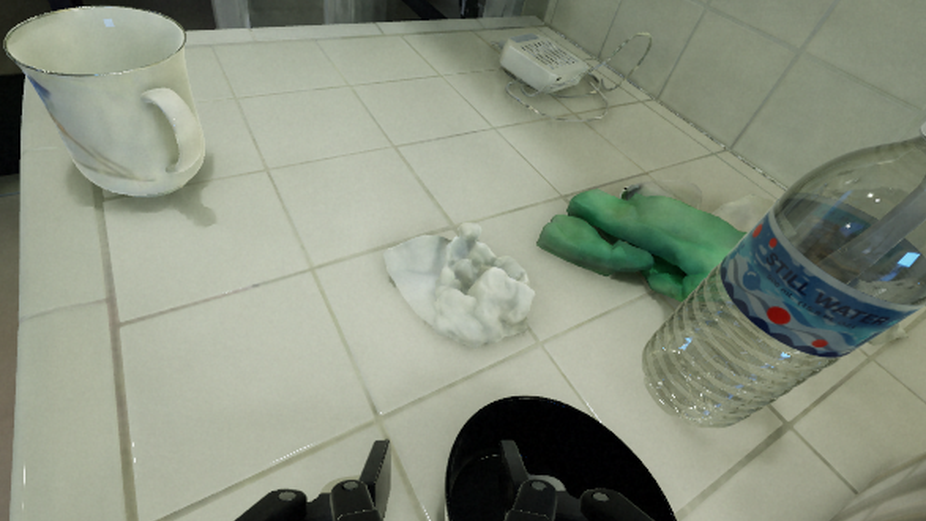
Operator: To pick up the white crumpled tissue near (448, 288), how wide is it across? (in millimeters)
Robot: about 76 mm
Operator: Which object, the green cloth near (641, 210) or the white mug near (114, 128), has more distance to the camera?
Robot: the green cloth
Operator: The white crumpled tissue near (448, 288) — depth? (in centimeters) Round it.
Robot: about 29 cm
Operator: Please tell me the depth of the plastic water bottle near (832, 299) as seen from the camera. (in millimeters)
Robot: about 176 mm
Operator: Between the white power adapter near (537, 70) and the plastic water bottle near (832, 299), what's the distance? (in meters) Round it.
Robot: about 0.40 m
